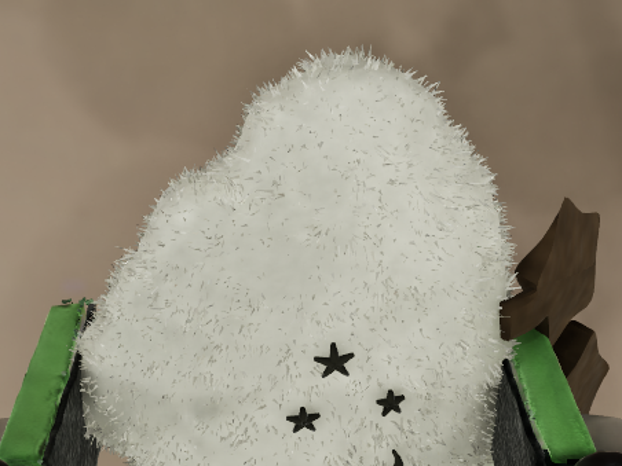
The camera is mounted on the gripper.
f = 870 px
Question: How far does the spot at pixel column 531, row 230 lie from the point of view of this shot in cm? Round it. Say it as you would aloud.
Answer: twenty-one centimetres

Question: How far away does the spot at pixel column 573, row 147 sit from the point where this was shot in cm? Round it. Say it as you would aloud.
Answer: nineteen centimetres

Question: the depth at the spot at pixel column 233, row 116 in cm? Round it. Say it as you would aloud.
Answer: nineteen centimetres

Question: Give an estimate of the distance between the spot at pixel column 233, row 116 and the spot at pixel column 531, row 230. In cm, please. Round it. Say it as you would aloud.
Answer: seven centimetres

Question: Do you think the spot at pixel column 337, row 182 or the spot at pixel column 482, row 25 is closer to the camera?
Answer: the spot at pixel column 337, row 182

